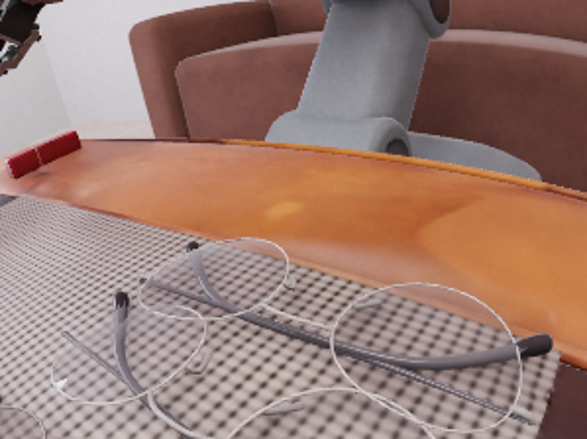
Camera distance of the spot at pixel column 509, row 414? A rough figure will do.
9 cm.
Say the depth of the spot at pixel column 262, row 26. A rough figure will do.
180 cm.
Based on this photo, what's the distance between the spot at pixel column 509, row 414 and the spot at pixel column 262, row 26? A rough figure will do.
192 cm.
If I'm looking through this camera, how far away is the spot at pixel column 342, row 118? A rough figure will do.
64 cm.
is the camera less than 40 cm away from the spot at pixel column 401, row 18
Nope.
